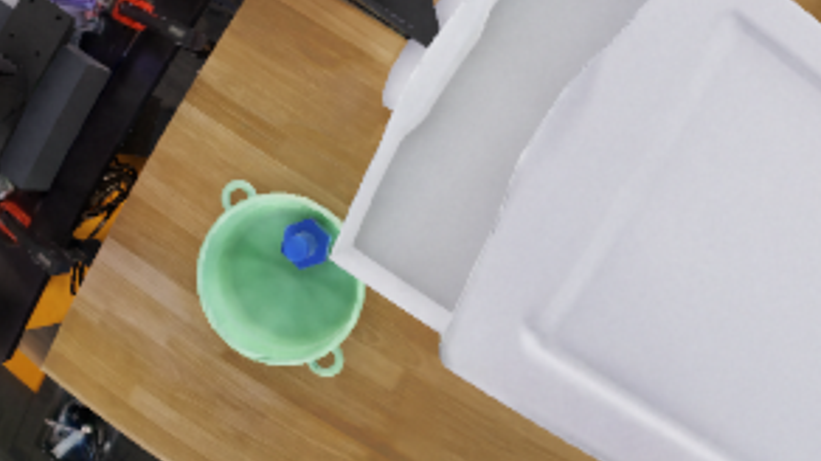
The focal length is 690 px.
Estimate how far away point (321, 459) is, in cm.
63.1
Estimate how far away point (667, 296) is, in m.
0.339
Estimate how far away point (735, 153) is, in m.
0.343
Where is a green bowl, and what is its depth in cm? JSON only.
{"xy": [310, 304], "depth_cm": 64.0}
